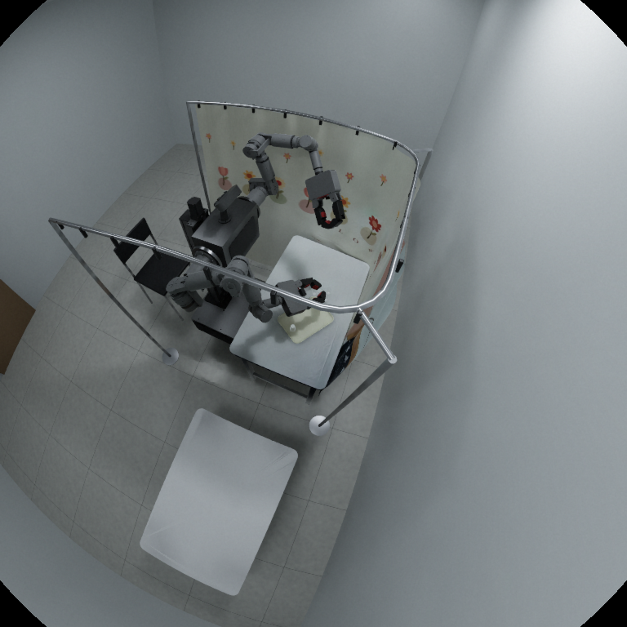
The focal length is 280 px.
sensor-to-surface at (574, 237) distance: 0.51 metres.
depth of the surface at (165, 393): 2.05 metres.
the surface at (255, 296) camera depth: 1.18 metres.
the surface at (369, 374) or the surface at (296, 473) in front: The surface at (296, 473).
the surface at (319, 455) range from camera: 1.95 metres.
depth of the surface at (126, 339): 2.23 metres.
